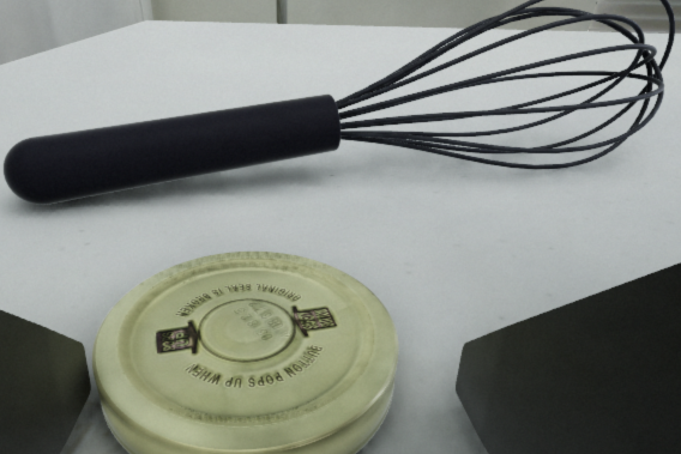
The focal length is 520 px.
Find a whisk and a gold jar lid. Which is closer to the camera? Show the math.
Whisk: pixel (104, 164), depth ≈ 17.9 cm
Gold jar lid: pixel (215, 377), depth ≈ 10.1 cm
Compare the depths: 10.1 < 17.9
Closer to the camera: gold jar lid
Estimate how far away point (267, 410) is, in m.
0.094
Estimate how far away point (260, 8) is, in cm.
94.4
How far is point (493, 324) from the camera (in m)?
0.130
